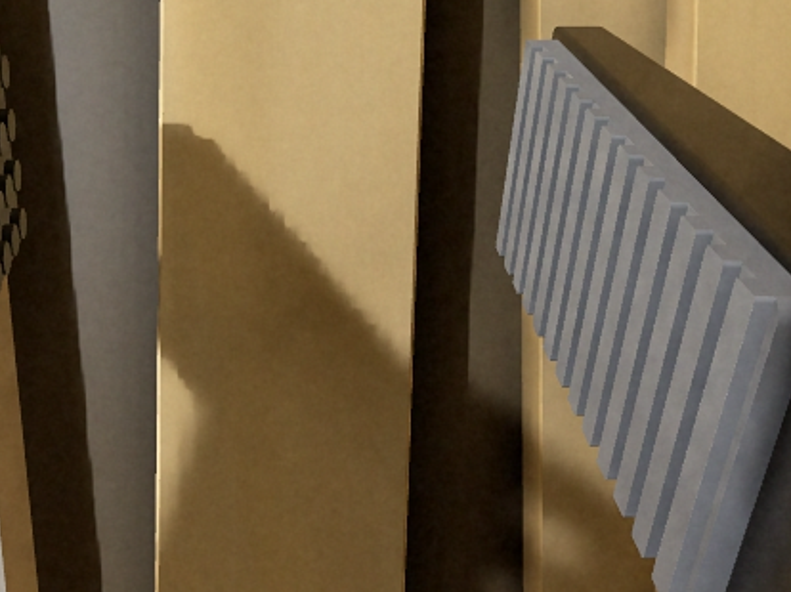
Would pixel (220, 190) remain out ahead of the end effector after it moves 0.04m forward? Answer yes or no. No.
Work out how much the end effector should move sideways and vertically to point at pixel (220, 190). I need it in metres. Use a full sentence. To line the gripper up with pixel (220, 190), it should move 0.005m to the left and 0.014m down.
